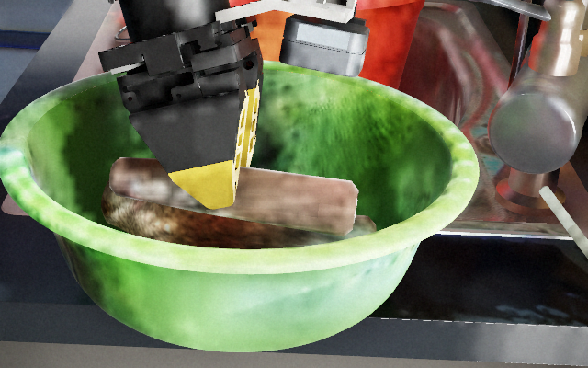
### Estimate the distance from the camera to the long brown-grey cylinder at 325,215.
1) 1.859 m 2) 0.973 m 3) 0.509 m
3

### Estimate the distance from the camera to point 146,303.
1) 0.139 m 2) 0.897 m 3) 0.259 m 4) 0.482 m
4

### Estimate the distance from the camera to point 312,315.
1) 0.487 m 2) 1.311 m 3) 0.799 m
1

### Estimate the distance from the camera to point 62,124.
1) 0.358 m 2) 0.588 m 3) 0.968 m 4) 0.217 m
2

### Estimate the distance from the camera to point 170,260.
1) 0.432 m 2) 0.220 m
1

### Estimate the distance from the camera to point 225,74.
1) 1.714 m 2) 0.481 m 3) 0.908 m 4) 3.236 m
2

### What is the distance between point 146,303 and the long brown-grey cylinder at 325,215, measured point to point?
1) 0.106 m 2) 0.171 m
1

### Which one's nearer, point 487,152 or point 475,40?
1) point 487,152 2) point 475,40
1

